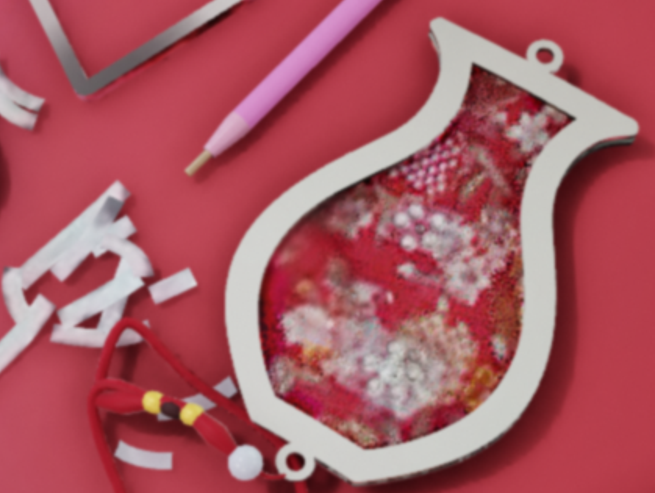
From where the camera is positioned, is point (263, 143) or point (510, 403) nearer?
point (510, 403)

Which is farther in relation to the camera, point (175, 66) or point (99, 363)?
point (175, 66)

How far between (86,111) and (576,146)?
0.419 feet

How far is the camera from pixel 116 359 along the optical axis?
449 millimetres

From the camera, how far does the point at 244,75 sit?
471mm

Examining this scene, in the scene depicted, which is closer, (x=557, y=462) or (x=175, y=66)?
(x=557, y=462)

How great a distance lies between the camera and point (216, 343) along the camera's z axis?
1.475ft

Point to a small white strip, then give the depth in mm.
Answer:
[99,340], 448 mm

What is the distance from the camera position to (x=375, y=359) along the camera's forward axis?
43.8 centimetres

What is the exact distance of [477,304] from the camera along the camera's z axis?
1.451 feet

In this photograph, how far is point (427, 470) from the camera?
0.431 meters

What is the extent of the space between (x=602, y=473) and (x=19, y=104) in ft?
0.580

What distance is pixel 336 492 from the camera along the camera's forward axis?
43.8cm

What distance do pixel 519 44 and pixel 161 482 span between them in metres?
0.148

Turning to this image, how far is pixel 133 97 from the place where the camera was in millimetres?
470

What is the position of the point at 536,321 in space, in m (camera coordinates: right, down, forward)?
(0.052, 0.018, 0.439)

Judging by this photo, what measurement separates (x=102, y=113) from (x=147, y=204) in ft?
0.093

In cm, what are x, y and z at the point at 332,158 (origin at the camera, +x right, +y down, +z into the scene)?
(0.1, -2.3, 46.4)
